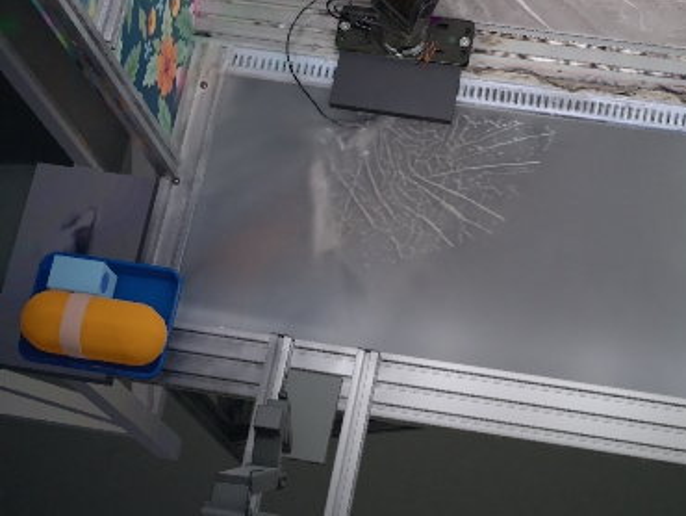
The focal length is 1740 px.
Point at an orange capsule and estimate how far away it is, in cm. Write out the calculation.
Location: (125, 320)
Endpoints: (20, 315), (166, 339)
Apparent size = √((166 − 20)² + (339 − 315)²) = 148 px
Physical size ≈ 20.0 cm
Depth = focal length × physical size ÷ apparent size = 1740 × 20.0 ÷ 148 = 235.1 cm
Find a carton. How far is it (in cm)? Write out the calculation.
Location: (97, 273)
Endpoints: (50, 272), (116, 281)
Apparent size = √((116 − 50)² + (281 − 272)²) = 67 px
Physical size ≈ 9.4 cm
Depth = focal length × physical size ÷ apparent size = 1740 × 9.4 ÷ 67 = 244.1 cm
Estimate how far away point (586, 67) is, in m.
2.537
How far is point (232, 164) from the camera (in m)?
2.531
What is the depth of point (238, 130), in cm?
255.0
